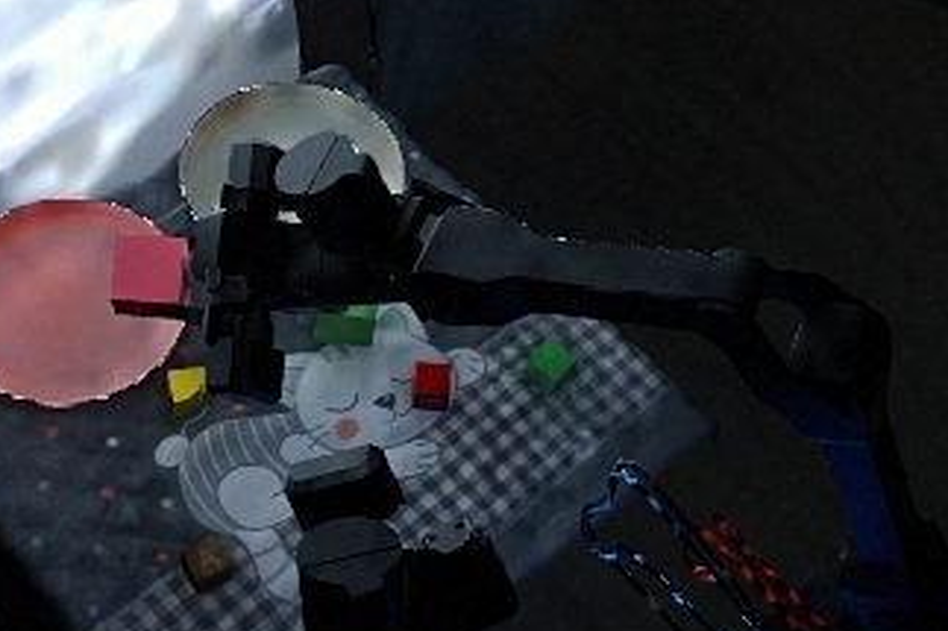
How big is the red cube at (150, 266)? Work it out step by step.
Real size ≈ 6.1 cm
Edges: (145, 316), (154, 235)
Size in the image = √((154 - 145)² + (316 - 235)²) = 81 px
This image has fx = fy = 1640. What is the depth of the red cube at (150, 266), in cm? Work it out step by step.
Distance from the camera = focal length × real size / size in the image = 1640 × 6.1 / 81 = 123.5 cm
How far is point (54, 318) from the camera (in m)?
1.352
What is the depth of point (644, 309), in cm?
102.5
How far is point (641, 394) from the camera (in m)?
1.396
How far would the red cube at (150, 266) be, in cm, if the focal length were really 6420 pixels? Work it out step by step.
Distance from the camera = focal length × real size / size in the image = 6420 × 6.1 / 81 = 483.5 cm
